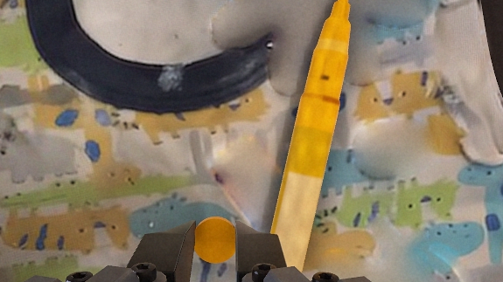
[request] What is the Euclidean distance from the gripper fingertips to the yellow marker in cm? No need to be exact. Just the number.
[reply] 7
